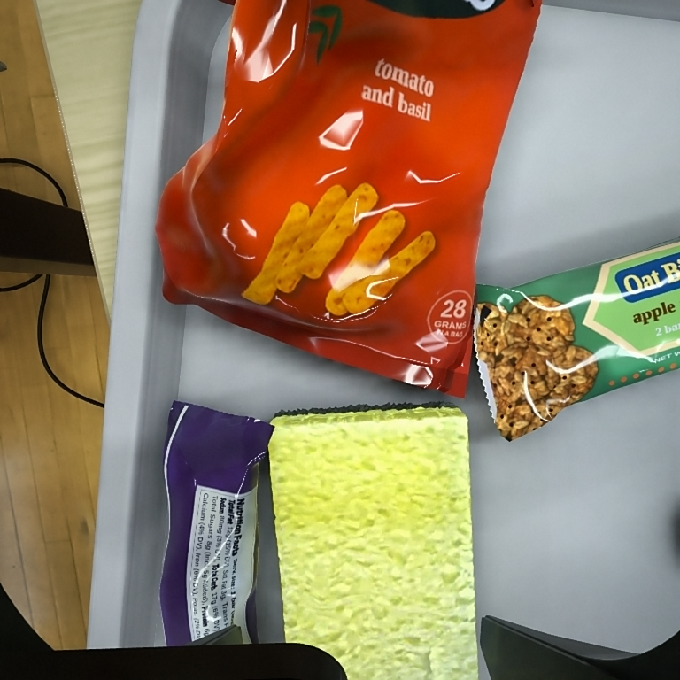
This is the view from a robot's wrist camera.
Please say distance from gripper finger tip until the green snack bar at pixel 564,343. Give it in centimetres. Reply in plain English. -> Straight-line range from the fingertips to the green snack bar at pixel 564,343: 11.3cm.
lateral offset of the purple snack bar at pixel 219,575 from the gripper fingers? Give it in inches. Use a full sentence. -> Lining my fingers up with the purple snack bar at pixel 219,575 takes a sideways move of 1.9in to the left.
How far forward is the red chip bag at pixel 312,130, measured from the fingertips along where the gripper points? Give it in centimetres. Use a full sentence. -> Along where the gripper points, the separation between its tips and the red chip bag at pixel 312,130 is 1.0cm.
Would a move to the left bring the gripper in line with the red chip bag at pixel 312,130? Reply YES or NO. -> YES.
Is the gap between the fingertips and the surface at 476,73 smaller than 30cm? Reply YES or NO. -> YES.
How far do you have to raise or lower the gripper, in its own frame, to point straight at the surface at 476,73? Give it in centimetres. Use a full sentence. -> The up/down move of the end effector in its own frame that lines it up with the surface at 476,73 is 16.5cm up.
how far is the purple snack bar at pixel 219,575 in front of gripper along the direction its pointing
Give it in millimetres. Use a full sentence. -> For the fingertips to be even with the purple snack bar at pixel 219,575, the arm must advance 13mm.
